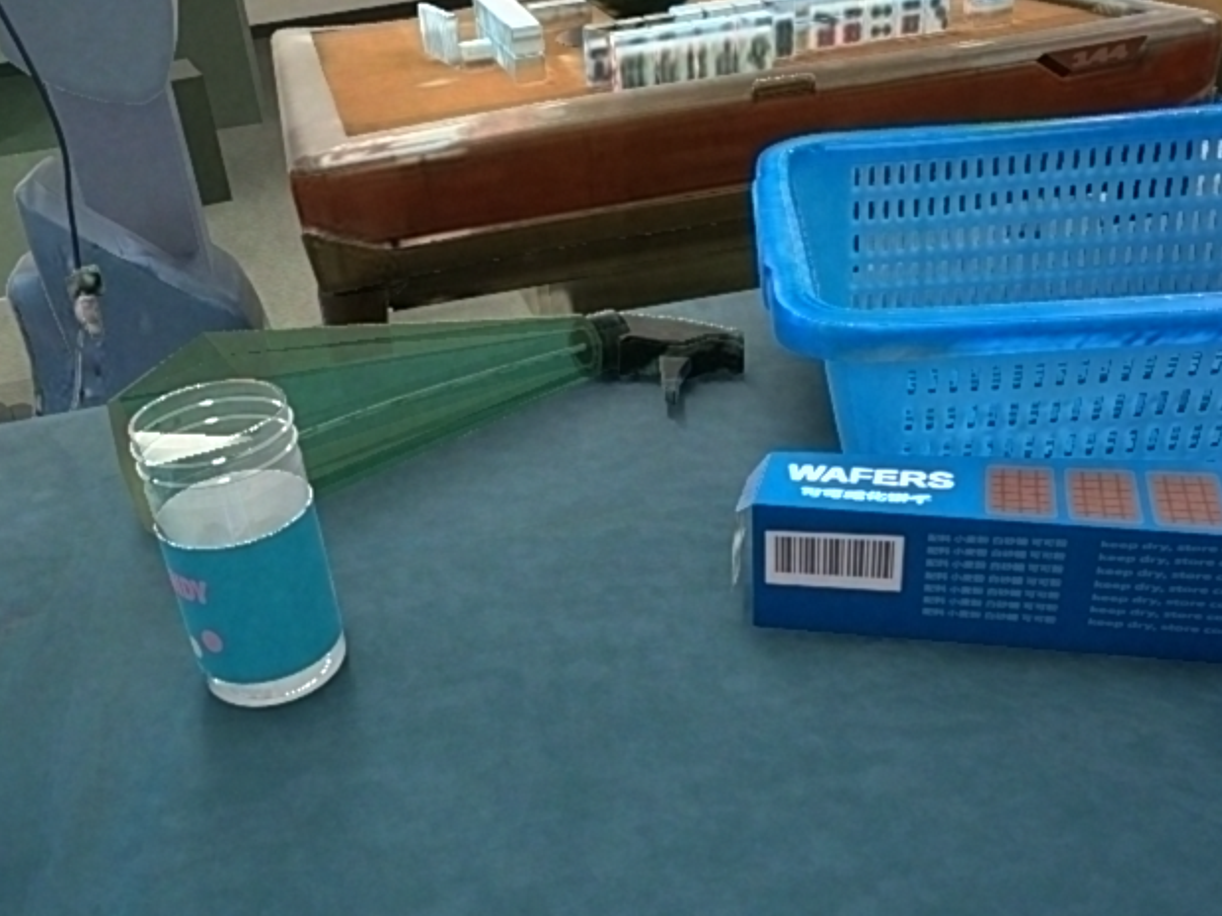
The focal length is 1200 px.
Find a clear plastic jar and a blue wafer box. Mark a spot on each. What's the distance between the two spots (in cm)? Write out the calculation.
Clear plastic jar: pixel (226, 447), depth: about 38.1 cm
Blue wafer box: pixel (1082, 557), depth: about 39.2 cm
Difference in the image plane: about 28.0 cm
Depth difference = 39.2 - 38.1 = 1.1 cm
Distance = sqrt(difference in the image plane^2 + depth difference^2) = sqrt(28.0^2 + 1.1^2) = 28.0 cm
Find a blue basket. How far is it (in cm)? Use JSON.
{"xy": [1009, 362], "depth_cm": 43.5}
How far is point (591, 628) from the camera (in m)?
0.46
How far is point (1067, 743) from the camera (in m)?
0.38
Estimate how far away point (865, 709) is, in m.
0.40
